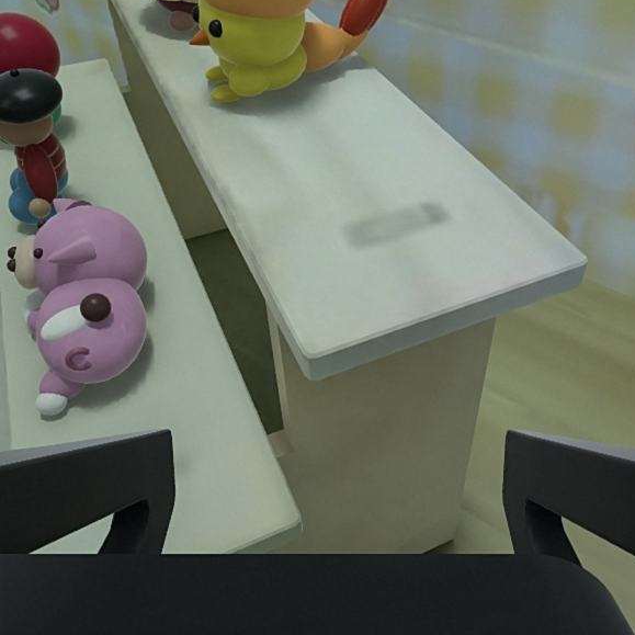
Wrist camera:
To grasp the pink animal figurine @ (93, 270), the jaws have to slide left.
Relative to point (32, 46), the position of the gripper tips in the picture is lower.
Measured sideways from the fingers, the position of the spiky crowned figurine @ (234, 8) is 1.1in to the left.
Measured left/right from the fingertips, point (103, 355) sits 2.5in to the left.
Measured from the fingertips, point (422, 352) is 2.4in away.
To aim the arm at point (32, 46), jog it 4.9in to the left and 3.7in up.
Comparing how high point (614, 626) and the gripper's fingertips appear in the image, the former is lower.
